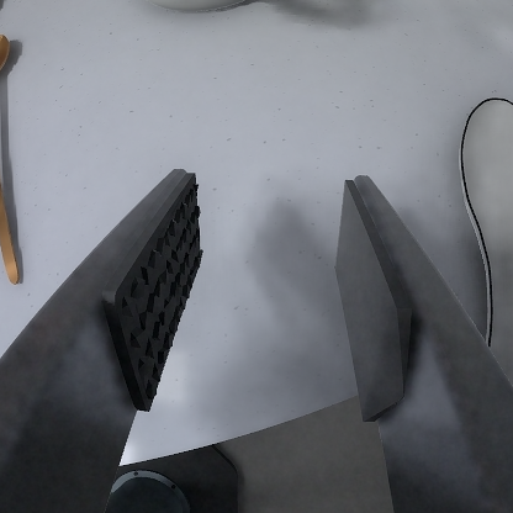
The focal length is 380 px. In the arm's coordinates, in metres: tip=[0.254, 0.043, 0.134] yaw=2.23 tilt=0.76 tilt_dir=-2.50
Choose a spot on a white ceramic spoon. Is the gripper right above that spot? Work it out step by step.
White ceramic spoon: at (492, 180)
Spot straight below the gripper: (268, 255)
Gap right in the image ≈ 0.090 m
Gap up in the image ≈ 0.034 m
Image right, in the arm's axes = (cos(yaw), sin(yaw)) = (cos(2.23), sin(2.23)) = (-0.612, 0.790)
Image up, in the arm's axes = (-sin(yaw), cos(yaw)) = (-0.790, -0.612)
Move = gap right × image right + gap up × image up = 0.090 × (-0.612, 0.790) + 0.034 × (-0.790, -0.612) = (-0.082, 0.050) m
Goal = tip + move = (0.254, 0.043) + (-0.082, 0.050) = (0.172, 0.093) m
Length of the move = √((-0.082)² + 0.050²) = 0.096 m
Lined up (within 0.02 m)? 0.096 ≥ 0.02, so no
